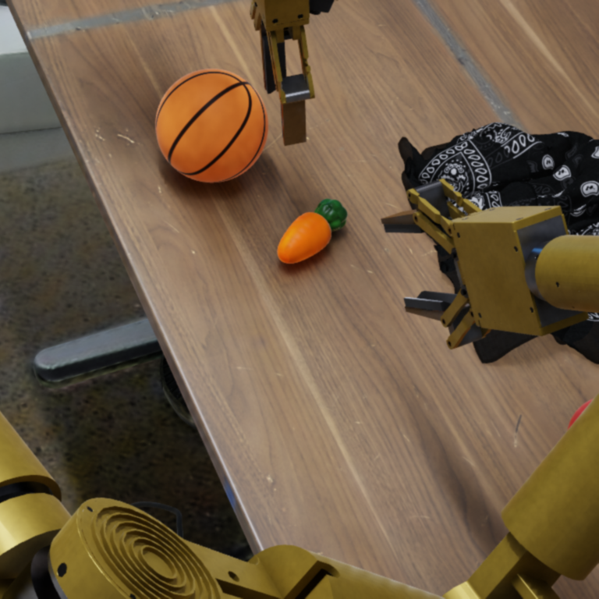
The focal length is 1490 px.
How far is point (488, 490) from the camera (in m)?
1.34
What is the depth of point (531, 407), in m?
1.40
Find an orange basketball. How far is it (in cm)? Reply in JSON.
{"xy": [204, 108], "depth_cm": 148.2}
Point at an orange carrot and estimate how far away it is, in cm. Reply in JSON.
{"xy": [323, 222], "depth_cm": 148.9}
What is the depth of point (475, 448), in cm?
137.0
